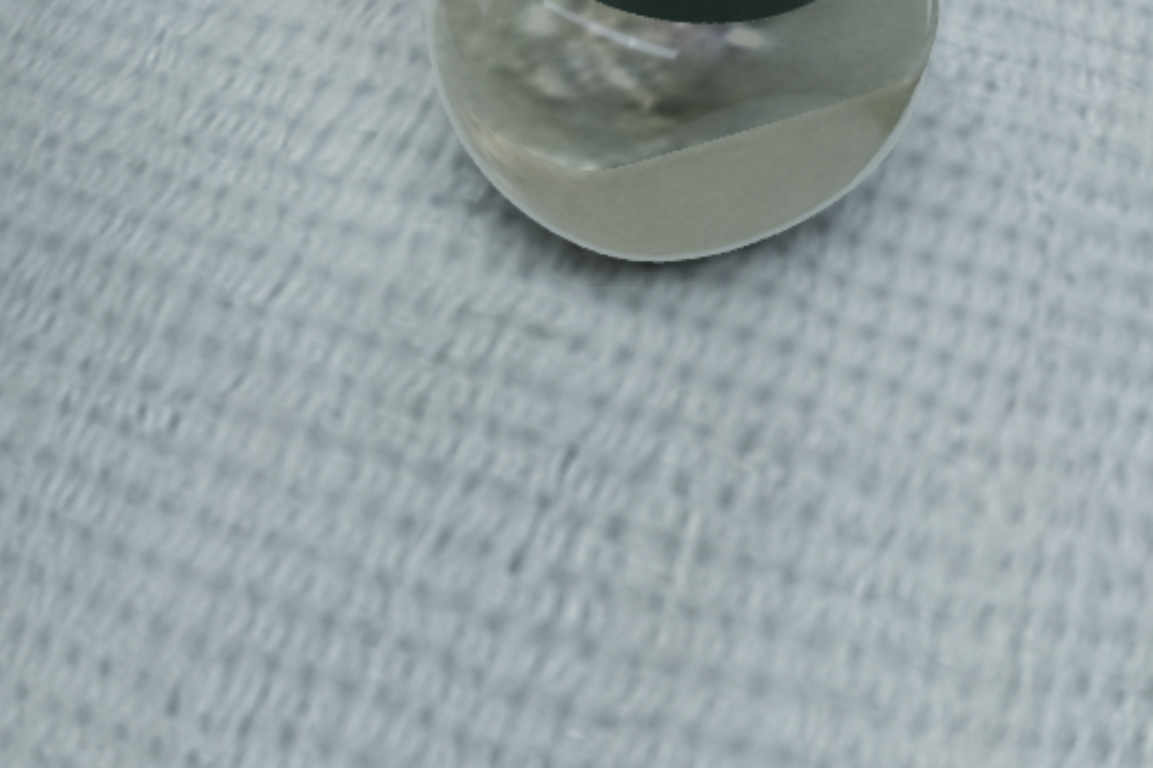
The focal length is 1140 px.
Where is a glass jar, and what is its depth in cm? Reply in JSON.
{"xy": [625, 127], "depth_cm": 17.5}
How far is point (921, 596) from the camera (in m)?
0.214
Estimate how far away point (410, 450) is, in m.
0.223
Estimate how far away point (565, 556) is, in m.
0.216
